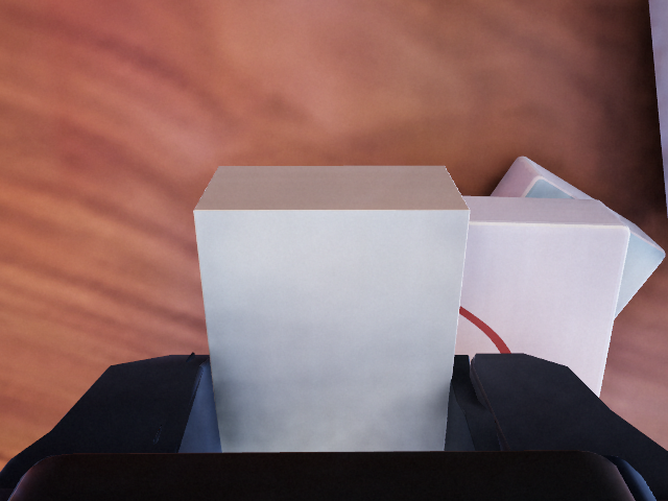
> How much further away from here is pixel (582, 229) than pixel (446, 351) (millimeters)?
27 millimeters.
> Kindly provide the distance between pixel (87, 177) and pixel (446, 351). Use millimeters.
86 millimeters.
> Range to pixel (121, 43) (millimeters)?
135 millimeters.
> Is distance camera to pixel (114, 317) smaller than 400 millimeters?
Yes.
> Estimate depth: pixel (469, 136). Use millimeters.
142 millimeters.
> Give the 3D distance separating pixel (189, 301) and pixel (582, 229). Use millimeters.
79 millimeters.
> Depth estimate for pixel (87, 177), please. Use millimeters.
144 millimeters.
